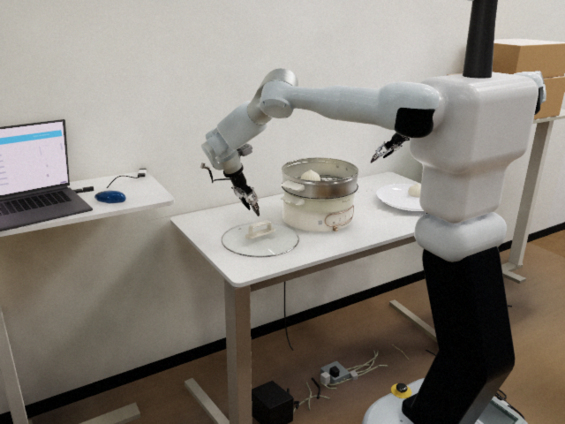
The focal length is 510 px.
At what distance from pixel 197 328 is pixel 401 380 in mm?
940

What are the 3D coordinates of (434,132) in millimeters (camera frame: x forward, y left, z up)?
(1307, -391, 203)

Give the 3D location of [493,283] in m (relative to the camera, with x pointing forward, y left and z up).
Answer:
(1.461, -0.607, -0.204)

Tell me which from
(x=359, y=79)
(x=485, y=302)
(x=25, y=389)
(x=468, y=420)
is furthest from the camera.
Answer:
(x=359, y=79)

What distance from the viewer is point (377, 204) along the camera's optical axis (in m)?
2.193

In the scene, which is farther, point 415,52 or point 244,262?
point 415,52

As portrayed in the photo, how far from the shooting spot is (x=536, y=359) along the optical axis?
7.855 feet

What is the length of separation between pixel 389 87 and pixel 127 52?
979 mm

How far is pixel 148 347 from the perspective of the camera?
221.3 cm

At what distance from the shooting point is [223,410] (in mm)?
2073

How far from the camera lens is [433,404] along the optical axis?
5.384ft

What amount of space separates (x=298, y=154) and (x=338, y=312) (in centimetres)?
94.4

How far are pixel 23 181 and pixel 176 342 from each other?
1.006m

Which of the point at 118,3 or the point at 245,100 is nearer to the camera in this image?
the point at 118,3

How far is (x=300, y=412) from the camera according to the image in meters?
2.065

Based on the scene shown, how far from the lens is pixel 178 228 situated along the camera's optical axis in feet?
6.389

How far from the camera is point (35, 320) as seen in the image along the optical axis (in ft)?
6.257
